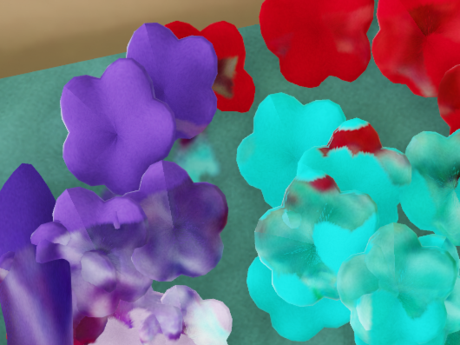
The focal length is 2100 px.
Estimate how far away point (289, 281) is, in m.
0.65
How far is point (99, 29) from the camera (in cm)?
70.5
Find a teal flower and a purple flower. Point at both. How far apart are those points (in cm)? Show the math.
Teal flower: pixel (299, 267), depth ≈ 65.0 cm
Purple flower: pixel (80, 215), depth ≈ 63.7 cm
Gap in the image plane ≈ 6.9 cm
Depth gap = 65.0 - 63.7 = 1.3 cm
Total distance = √(gap in the image plane² + depth gap²) = √(6.9² + 1.3²) = 7.0 cm
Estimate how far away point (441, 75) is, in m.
0.67
